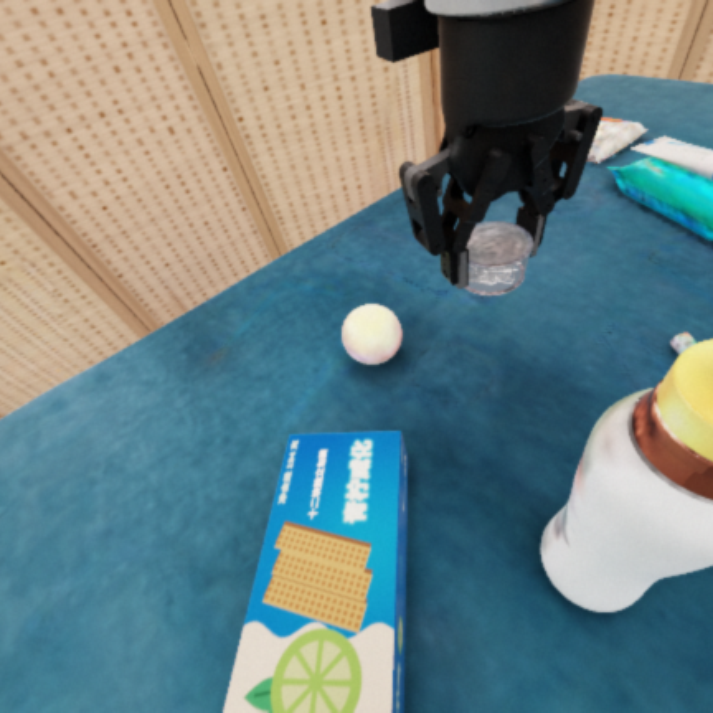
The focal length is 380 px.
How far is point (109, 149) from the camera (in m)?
0.881
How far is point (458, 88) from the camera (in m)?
0.203
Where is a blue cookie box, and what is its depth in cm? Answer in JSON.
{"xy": [325, 502], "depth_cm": 27.8}
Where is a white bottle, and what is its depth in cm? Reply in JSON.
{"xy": [697, 515], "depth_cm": 12.6}
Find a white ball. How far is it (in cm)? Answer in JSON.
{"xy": [363, 335], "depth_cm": 37.2}
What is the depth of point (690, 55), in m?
1.024
